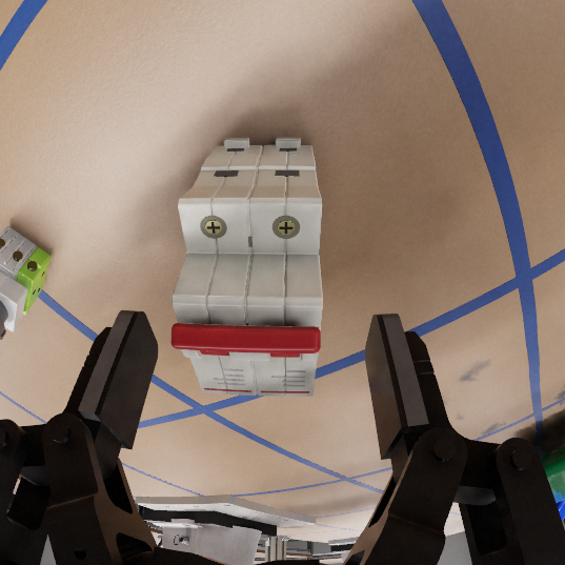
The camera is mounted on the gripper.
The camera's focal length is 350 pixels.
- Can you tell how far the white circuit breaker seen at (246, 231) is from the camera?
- 3.4 inches
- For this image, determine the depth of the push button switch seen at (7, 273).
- 5.3 inches
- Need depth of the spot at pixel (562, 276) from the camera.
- 6.3 inches
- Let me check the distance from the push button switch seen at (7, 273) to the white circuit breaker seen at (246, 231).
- 5.3 inches
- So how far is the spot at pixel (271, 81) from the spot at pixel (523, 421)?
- 15.8 inches
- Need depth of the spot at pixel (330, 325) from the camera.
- 7.3 inches
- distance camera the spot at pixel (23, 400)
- 11.7 inches
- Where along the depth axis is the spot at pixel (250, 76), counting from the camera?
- 4.0 inches
